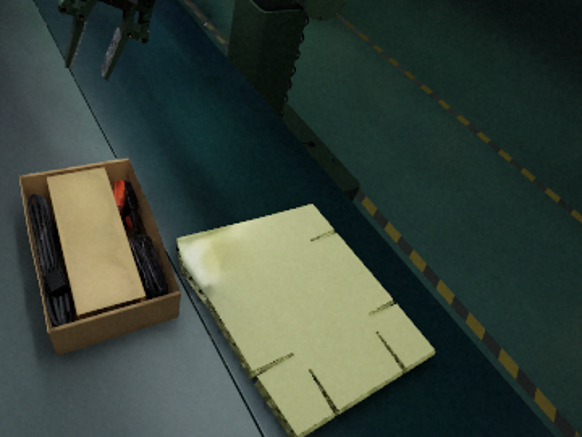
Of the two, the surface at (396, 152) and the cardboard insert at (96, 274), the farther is the surface at (396, 152).
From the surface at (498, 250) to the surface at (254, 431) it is 1746mm.
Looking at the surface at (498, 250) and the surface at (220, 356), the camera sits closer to the surface at (220, 356).
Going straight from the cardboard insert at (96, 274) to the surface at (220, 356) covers 194mm.
